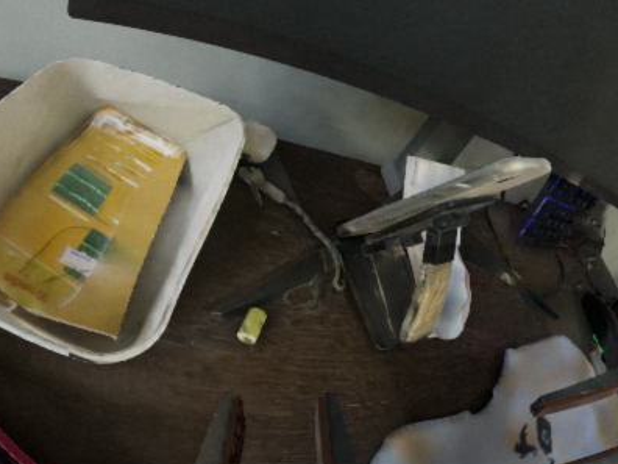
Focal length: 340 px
gripper has to go left to reach the small yellow-green cylinder? Answer yes or no.
yes
To reach the white plastic tub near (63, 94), how far do I go left or right, up or down, forward or back?
left by 16.9 centimeters / up by 14.4 centimeters / forward by 12.0 centimeters
Which way should you move, and how far in each direction, so you point directly at the yellow packet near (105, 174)?
left by 13.2 centimeters / up by 8.2 centimeters
Looking at the fingertips, which is closer: the phone near (381, 219) or the black phone stand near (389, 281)?
the phone
